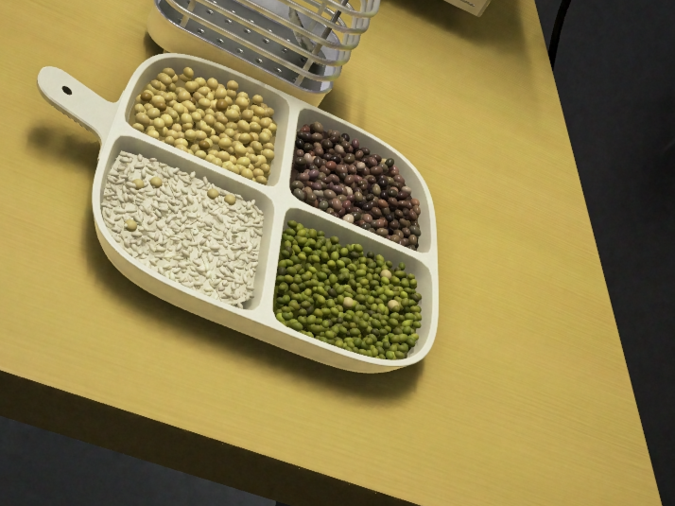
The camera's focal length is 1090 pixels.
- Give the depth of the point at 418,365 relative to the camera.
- About 0.486 meters
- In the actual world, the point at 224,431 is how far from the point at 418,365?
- About 0.112 meters
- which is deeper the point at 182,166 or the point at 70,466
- The point at 70,466
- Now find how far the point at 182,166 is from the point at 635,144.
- About 0.572 meters
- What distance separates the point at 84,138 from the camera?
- About 0.484 meters
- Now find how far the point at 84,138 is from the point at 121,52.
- About 0.076 meters
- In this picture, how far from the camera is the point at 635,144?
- About 0.945 meters
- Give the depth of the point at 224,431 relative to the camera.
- About 0.407 meters
